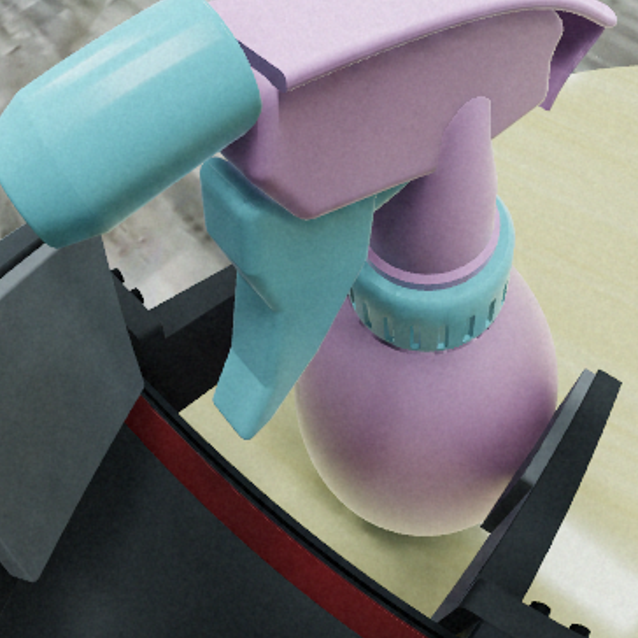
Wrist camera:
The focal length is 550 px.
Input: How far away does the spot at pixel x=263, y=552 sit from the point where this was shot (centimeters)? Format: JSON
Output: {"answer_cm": 7.7}
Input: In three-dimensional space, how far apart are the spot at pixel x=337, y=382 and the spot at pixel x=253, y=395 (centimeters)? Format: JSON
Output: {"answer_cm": 3.7}
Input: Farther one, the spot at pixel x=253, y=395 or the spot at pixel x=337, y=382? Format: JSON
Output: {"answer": "spot at pixel x=337, y=382"}
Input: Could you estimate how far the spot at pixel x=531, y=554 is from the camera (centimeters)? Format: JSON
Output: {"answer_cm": 8.6}
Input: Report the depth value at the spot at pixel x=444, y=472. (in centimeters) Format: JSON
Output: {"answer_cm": 11.4}
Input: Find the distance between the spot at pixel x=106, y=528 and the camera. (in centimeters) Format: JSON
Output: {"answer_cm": 7.6}
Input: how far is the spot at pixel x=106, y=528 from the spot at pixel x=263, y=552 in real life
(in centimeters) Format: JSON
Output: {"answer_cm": 2.4}
